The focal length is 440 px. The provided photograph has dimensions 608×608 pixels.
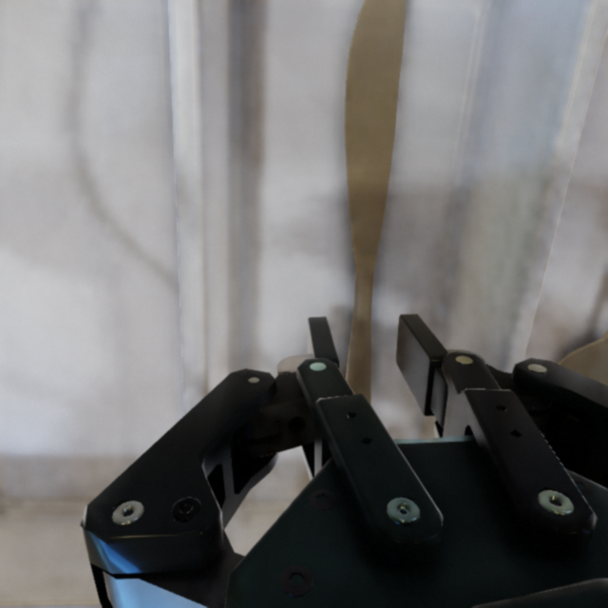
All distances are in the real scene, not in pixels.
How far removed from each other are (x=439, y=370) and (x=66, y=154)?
0.159 m

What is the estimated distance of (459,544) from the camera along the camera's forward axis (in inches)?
2.86

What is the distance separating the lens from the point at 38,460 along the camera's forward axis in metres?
0.217

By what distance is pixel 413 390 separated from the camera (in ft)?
0.501

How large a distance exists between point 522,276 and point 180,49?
5.05 inches

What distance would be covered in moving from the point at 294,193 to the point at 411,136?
52 mm

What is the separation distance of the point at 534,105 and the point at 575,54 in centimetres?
1.8

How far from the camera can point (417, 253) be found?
0.636 ft

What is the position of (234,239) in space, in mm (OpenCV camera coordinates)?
(-29, -27, 183)

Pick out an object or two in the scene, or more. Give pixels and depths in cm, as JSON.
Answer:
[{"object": "silver knife", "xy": [368, 195], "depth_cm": 18.0}]

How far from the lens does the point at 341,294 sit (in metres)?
0.198

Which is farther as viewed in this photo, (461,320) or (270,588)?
(461,320)

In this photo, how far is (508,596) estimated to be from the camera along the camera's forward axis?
6.4 centimetres

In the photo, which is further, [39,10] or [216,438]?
[39,10]

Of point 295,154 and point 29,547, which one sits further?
point 29,547

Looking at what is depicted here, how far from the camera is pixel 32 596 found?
189 millimetres

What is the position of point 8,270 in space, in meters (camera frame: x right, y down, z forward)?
(-0.124, -0.014, 0.184)

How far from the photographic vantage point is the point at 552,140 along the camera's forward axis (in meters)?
0.137
